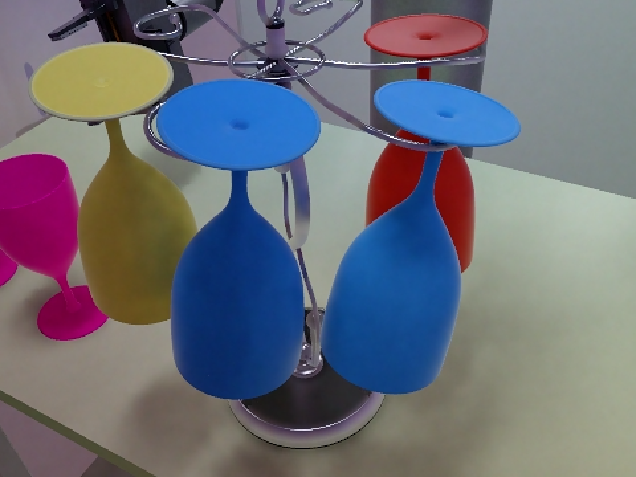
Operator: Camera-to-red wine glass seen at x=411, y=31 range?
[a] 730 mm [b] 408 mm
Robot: b
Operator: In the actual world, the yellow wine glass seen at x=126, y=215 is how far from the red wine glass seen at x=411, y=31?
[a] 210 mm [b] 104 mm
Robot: a
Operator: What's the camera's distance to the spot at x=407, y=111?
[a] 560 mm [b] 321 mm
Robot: b
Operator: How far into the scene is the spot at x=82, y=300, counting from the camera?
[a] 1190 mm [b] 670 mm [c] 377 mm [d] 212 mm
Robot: b
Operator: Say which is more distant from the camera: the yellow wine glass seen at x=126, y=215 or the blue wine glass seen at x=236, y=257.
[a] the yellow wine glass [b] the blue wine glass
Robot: a
